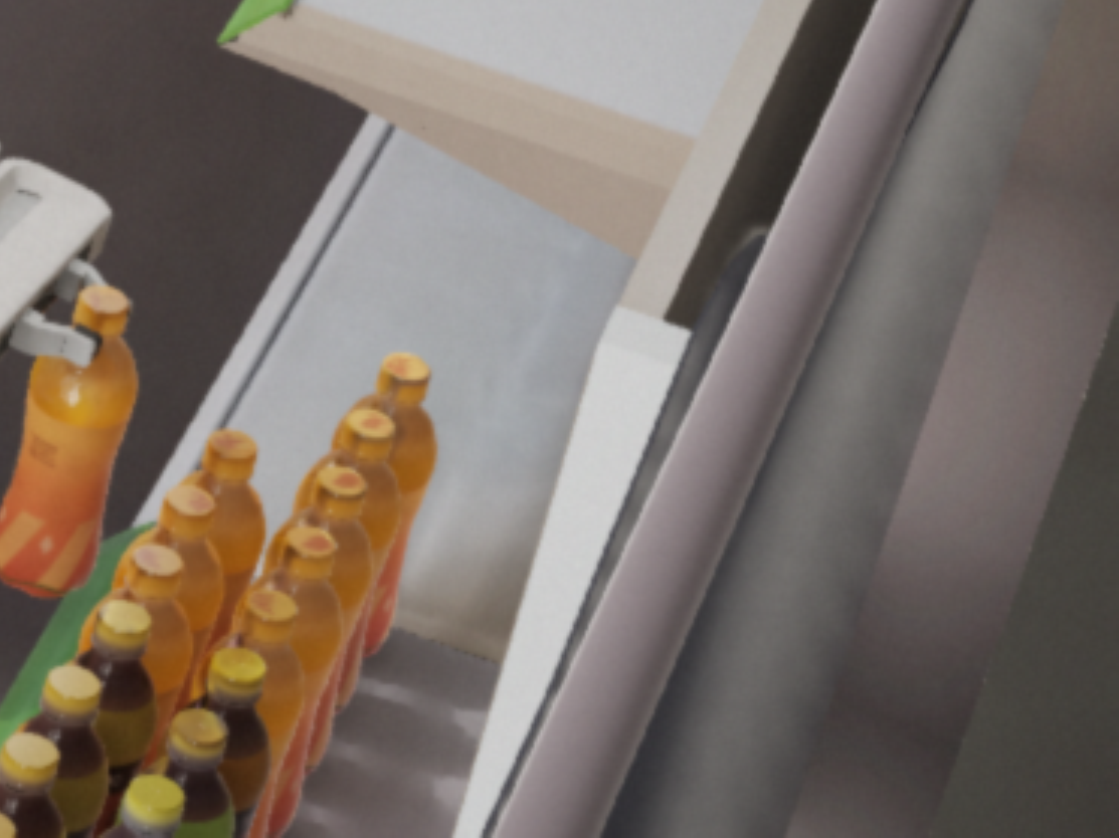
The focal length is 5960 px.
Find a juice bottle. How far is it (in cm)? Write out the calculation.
Location: (76, 423)
Edge pixels: (24, 430), (117, 452)
Apparent size = sqrt((117 - 24)^2 + (452 - 430)^2) = 96 px
Physical size: about 5.7 cm
Depth = focal length * physical size / apparent size = 5960 * 5.7 / 96 = 353.9 cm
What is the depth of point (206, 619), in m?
3.447
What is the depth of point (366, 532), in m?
3.537
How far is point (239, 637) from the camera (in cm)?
337.1
